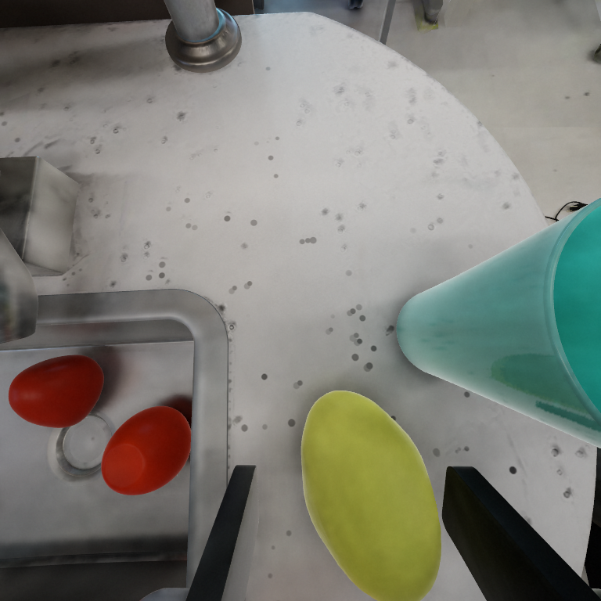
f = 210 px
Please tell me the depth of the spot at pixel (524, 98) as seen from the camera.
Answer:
78.8 cm
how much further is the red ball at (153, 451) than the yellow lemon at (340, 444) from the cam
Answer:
6.0 cm
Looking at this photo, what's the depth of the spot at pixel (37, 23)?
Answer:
13.3 cm
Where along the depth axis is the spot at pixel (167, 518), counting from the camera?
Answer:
14.4 cm
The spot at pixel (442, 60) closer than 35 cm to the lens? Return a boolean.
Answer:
False
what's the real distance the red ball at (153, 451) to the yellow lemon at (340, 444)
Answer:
12.1 cm
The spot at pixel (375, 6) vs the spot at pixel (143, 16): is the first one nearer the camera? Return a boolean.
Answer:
False
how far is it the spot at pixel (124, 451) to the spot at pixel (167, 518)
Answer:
6.8 cm
